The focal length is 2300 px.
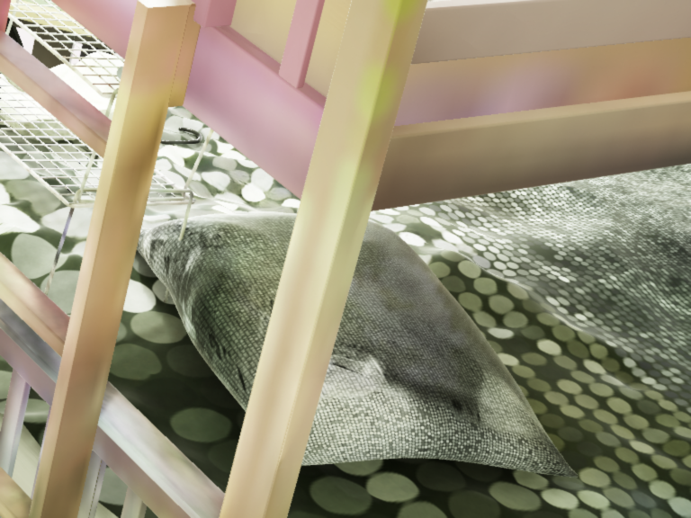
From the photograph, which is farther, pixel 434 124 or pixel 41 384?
pixel 41 384

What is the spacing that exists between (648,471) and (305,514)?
0.59m

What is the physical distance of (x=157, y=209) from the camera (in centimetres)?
391.2

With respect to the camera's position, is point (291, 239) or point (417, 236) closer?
point (291, 239)

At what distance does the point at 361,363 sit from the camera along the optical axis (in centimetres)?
330.0

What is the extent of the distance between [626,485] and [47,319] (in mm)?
971

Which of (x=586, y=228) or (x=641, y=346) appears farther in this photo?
(x=586, y=228)

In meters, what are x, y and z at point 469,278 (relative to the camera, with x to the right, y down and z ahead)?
(0.210, 0.033, 3.900)

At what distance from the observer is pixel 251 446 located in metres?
2.78

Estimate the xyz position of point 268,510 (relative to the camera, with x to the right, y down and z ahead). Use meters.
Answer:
(-0.093, 0.303, 2.778)

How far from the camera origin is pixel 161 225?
12.095 feet

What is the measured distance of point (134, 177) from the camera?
2829mm

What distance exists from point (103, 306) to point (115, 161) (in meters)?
0.21

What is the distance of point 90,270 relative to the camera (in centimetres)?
286.7

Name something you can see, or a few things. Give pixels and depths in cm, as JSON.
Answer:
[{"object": "white wire shelf rack", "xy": [51, 273], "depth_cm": 350.7}]

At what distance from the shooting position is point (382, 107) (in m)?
2.54

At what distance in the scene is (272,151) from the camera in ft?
8.86
